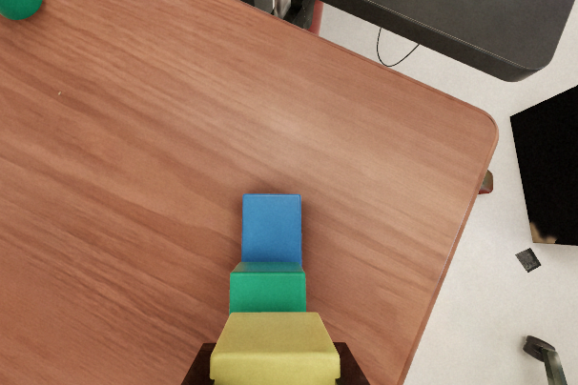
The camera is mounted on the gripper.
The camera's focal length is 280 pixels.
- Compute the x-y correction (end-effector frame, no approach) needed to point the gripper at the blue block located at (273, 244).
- In the plane at right angles to the fingers, the tool must move to align with the blue block located at (273, 244) by 0.0 in left and 1.3 in up.
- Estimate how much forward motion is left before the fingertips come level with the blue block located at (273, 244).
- Counting only the direction the gripper points, the blue block located at (273, 244) is ahead of the jaw tips by 2.1 in.
